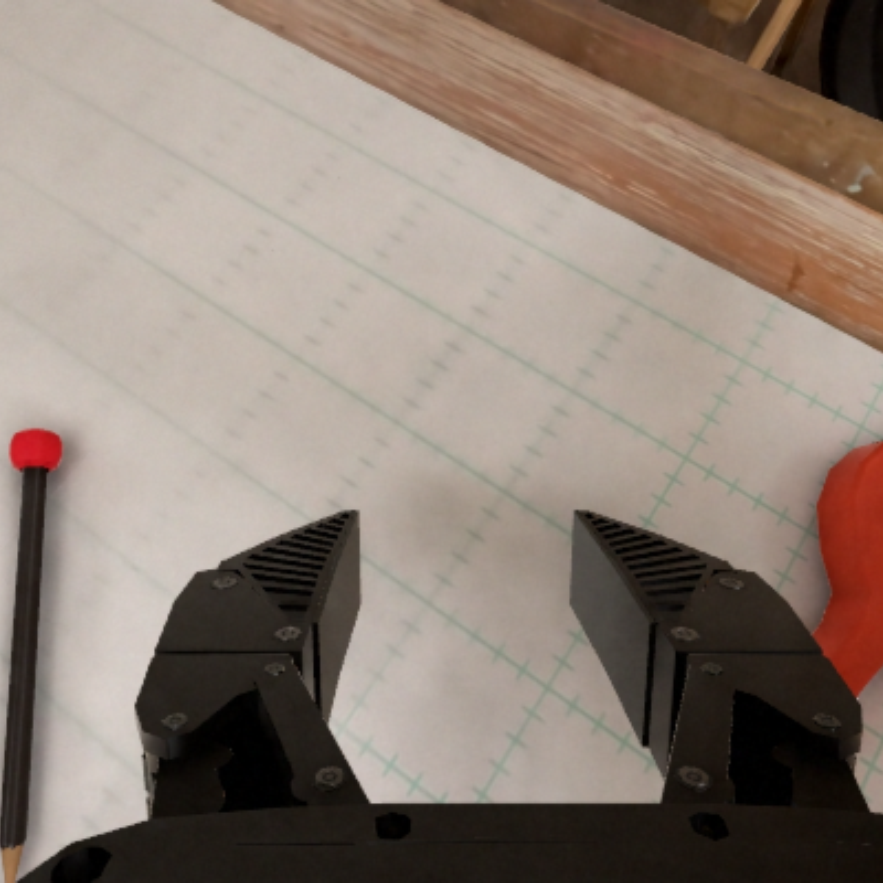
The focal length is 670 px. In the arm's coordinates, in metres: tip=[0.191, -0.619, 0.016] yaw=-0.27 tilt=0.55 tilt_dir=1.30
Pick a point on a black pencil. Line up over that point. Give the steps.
Black pencil: pixel (32, 541)
Where the gripper would land: (458, 583)
Error right in the picture ≈ -0.150 m
Error up in the picture ≈ 0.013 m
Picture right, in the arm's axes = (cos(yaw), sin(yaw)) = (cos(-0.27), sin(-0.27)) = (0.964, -0.267)
Picture up, in the arm's axes = (-sin(yaw), cos(yaw)) = (0.267, 0.964)
Move = error right × picture right + error up × picture up = -0.150 × (0.964, -0.267) + 0.013 × (0.267, 0.964) = (-0.141, 0.053) m
Target = tip + move = (0.191, -0.619) + (-0.141, 0.053) = (0.050, -0.566) m
Distance to move = √((-0.141)² + 0.053²) = 0.151 m
Lined up before the move (within 0.02 m)? 0.151 ≥ 0.02, so no
